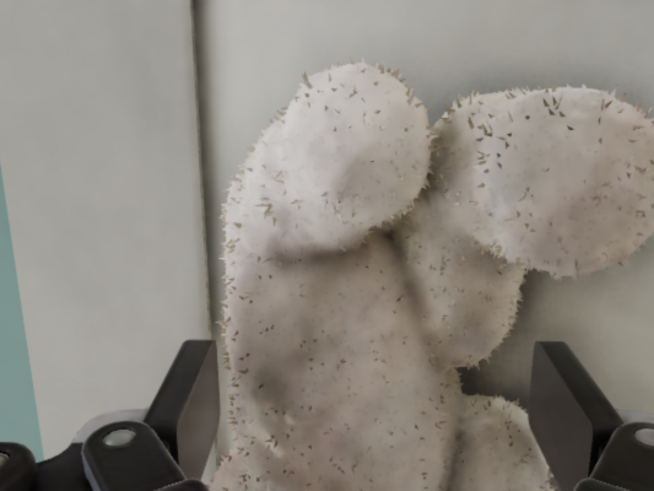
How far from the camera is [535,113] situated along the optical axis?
12.5 centimetres

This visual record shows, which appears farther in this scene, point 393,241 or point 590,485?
point 393,241

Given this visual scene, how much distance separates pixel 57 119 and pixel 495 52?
0.424ft

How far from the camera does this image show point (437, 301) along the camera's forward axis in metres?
0.155

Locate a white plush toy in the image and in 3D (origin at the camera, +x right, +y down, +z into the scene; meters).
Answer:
(325, 235), at (0.000, -0.002, 0.144)

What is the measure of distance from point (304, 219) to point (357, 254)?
0.019m

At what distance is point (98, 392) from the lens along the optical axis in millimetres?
241

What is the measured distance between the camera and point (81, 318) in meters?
0.232

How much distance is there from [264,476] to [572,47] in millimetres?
121

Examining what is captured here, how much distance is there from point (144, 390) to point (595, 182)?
171mm

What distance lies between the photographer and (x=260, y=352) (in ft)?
0.524

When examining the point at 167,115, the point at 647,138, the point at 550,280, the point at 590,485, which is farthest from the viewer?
the point at 167,115

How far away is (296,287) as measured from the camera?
153mm

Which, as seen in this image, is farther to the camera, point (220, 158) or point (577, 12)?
point (220, 158)

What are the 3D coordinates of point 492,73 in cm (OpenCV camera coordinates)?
(4.0, -4.1, 16.6)

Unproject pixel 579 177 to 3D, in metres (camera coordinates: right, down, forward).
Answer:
(0.043, -0.012, 0.118)

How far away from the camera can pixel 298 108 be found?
0.433 feet

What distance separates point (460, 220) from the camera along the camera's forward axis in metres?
0.140
